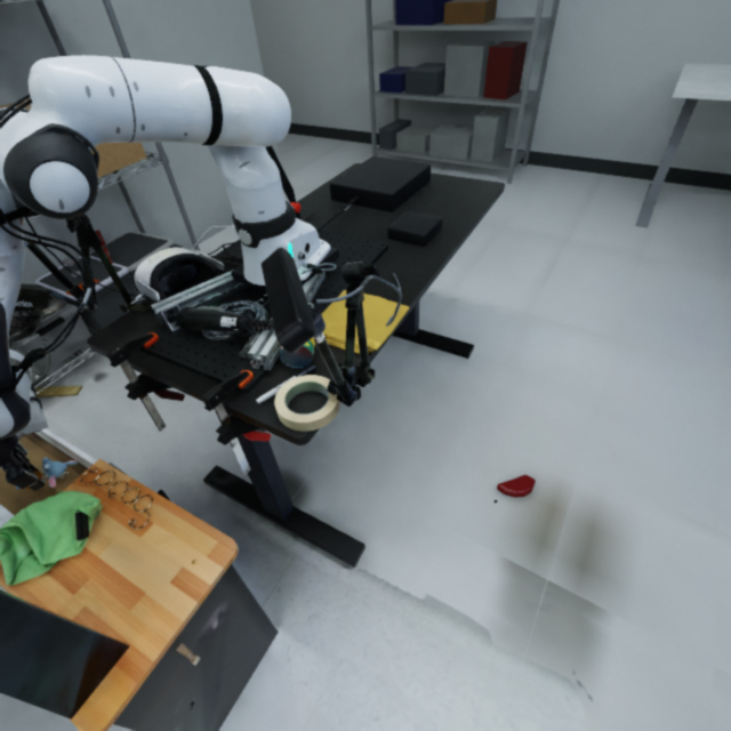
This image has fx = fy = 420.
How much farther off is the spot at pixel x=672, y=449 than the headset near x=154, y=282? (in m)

0.53 m

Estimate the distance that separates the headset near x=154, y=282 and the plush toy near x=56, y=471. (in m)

0.47 m

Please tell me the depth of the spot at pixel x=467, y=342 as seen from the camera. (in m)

1.96 m

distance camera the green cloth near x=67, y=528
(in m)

0.77 m

